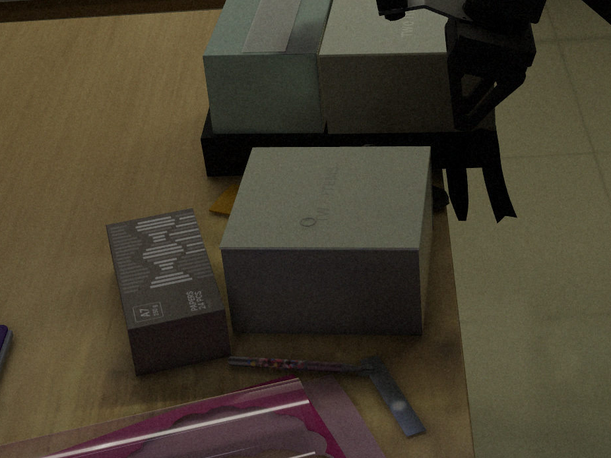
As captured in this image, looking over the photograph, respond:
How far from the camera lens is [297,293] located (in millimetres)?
1261

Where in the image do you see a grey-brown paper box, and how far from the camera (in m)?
[147, 267], 1.306 m

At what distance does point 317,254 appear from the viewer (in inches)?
48.51

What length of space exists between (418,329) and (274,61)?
14.80 inches

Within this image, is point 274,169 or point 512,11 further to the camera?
point 274,169

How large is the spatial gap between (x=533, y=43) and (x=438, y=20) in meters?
0.43

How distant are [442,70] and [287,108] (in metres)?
0.18

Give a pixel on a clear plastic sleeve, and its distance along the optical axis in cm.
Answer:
[164, 441], 108.8 cm

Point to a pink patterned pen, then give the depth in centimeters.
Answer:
(292,366), 123.6 centimeters

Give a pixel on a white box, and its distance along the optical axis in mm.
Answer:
[368,269], 1234 mm

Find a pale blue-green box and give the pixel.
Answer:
(236, 99)

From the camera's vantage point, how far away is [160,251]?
1329 mm

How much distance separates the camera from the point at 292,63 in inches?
57.53

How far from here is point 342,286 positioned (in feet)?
4.10

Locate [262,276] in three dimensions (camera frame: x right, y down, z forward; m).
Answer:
(-0.041, 0.045, 1.255)

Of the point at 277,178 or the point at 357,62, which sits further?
the point at 357,62

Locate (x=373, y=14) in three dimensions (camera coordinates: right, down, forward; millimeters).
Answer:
(80, -252, 1521)

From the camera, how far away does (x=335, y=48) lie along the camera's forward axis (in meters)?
1.46

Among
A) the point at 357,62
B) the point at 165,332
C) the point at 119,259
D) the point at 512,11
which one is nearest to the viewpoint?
the point at 512,11

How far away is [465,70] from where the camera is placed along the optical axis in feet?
3.55

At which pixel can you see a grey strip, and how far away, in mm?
(387, 387), 1208 mm

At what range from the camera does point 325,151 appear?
4.515 ft

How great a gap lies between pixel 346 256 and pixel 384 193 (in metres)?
0.10
